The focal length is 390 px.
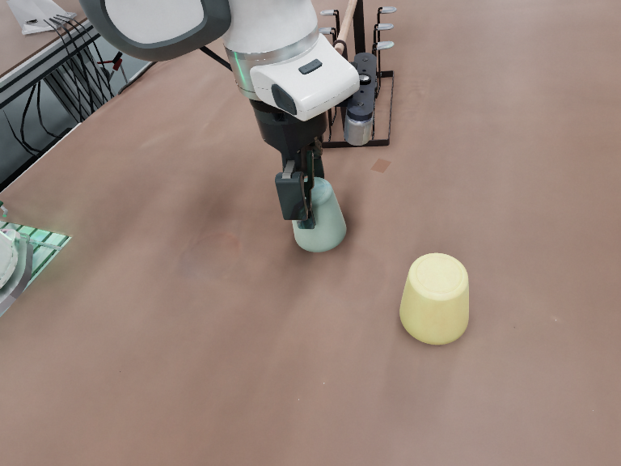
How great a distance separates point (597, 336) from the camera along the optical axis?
1.317 ft

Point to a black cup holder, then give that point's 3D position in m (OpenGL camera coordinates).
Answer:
[357,8], at (0.087, 0.412, -0.707)

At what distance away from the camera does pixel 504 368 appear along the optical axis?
39.8 centimetres

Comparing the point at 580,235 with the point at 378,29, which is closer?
the point at 580,235

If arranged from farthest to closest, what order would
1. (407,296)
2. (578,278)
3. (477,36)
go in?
(477,36), (578,278), (407,296)

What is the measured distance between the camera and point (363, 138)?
0.358 metres

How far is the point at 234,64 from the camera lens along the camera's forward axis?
34.7 cm

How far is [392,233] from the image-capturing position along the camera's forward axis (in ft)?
1.760

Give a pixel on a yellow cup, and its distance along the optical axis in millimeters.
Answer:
(428, 296), 375 millimeters

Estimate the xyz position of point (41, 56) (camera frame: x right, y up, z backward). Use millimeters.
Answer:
(-944, 621, -1353)

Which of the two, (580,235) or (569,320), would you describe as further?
(580,235)

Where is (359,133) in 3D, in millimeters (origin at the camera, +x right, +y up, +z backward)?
(45, 91, -352)

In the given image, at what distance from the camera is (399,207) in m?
0.565

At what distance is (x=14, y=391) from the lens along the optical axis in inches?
19.07

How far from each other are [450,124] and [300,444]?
1.802ft

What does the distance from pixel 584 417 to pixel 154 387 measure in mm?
449

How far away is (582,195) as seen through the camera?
0.519 metres

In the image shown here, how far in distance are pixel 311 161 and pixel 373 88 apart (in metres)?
0.106

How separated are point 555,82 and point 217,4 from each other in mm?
652
